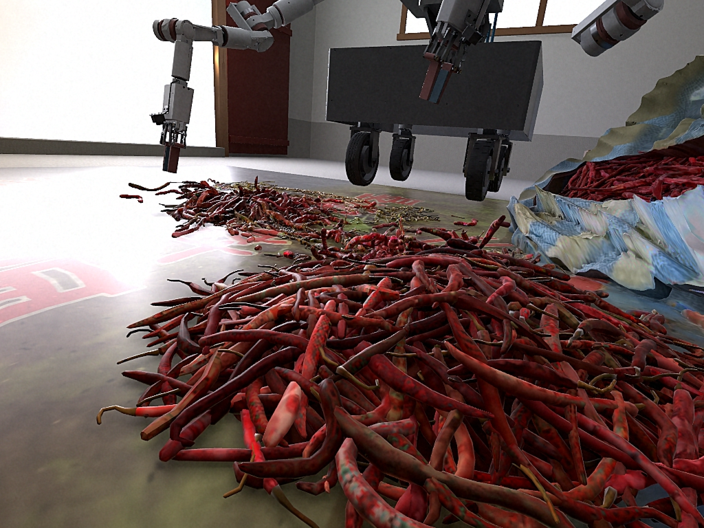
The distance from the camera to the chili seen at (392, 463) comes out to 6.2 inches.
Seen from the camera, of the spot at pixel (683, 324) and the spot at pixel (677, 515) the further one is the spot at pixel (683, 324).
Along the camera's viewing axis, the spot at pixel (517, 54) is 34.1 inches out.
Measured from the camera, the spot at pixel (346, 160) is 44.7 inches away.
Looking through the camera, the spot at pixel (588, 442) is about 6.8 inches away.
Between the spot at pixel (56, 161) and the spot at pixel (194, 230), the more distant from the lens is the spot at pixel (56, 161).
